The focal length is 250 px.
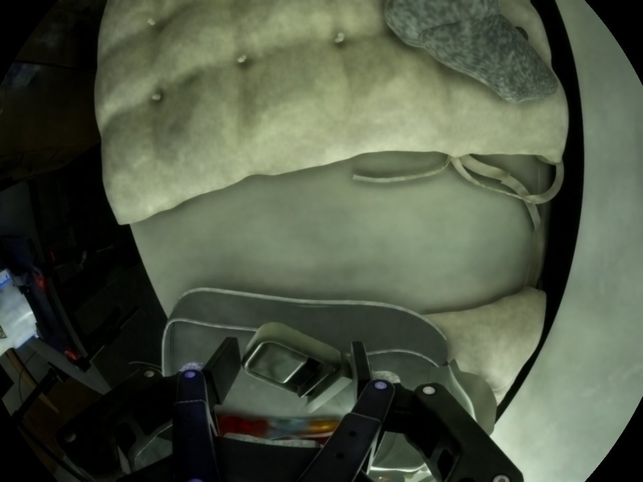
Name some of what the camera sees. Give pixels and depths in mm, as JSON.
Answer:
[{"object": "small rectangular holder", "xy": [315, 378], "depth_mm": 119}, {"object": "grey mottled cloth", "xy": [497, 51], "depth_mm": 78}]

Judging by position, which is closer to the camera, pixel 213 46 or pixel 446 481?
pixel 446 481

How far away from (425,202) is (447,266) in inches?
2.97

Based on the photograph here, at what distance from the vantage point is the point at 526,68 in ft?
0.270

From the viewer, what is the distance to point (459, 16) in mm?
69

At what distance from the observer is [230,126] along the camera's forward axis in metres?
0.130

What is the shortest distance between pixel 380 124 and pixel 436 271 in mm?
166

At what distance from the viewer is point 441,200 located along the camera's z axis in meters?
0.208

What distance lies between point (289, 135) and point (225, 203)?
10.8 cm

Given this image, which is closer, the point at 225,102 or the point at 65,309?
the point at 225,102

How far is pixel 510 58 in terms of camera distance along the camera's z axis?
3.10 inches

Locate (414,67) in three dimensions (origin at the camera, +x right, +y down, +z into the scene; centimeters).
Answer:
(5.4, -10.1, 11.1)

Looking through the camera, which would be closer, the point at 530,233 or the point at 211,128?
the point at 211,128

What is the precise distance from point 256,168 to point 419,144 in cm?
11.3

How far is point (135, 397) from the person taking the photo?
0.202 ft

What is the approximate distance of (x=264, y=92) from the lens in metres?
0.120

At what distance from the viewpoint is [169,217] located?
0.215 meters

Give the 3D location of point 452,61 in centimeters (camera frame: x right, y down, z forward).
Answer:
(6.9, -9.5, 9.3)
